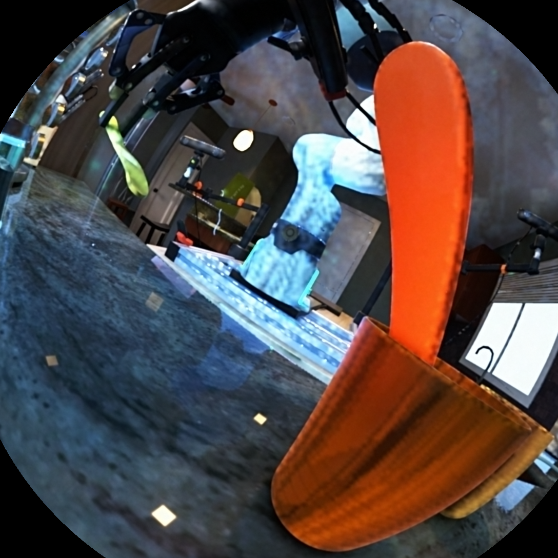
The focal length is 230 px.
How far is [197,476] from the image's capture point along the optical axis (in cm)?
6.1

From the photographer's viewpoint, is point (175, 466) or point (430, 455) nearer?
point (430, 455)

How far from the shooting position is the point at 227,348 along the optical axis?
18.1cm

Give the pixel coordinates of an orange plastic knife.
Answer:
(422,145)

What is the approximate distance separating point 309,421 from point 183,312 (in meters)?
0.16

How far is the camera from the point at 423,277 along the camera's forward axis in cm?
3.8

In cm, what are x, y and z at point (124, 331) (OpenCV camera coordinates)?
(-10.1, 3.3, 12.0)

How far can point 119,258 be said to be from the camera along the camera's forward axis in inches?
8.40

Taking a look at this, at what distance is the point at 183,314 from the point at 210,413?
111 mm

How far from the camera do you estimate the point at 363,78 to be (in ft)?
0.56

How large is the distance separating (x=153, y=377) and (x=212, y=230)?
1669mm

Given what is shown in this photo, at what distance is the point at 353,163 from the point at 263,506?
0.48 metres

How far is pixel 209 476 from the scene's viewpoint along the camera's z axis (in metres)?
0.06

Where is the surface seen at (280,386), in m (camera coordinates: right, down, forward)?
(0.000, 0.085, 0.165)

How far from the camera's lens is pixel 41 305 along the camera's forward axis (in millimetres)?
81

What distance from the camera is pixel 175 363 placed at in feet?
0.41

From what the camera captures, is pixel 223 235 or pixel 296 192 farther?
pixel 223 235

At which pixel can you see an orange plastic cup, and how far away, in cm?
(335, 482), 4.2 cm

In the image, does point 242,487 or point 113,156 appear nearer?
point 242,487
